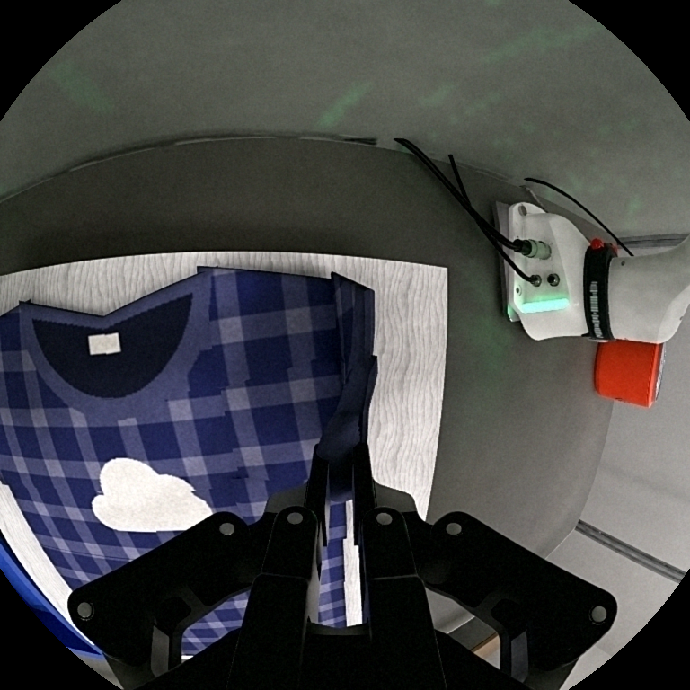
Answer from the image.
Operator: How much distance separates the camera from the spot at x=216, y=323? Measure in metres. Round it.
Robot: 0.15 metres
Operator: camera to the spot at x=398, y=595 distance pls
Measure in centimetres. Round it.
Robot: 4 centimetres
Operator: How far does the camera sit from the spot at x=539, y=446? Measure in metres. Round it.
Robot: 0.47 metres
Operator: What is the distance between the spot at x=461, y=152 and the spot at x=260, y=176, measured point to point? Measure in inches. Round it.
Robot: 10 inches
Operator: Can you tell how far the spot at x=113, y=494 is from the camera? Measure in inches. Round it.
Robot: 5 inches
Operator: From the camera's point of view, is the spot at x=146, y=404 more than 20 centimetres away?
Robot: No
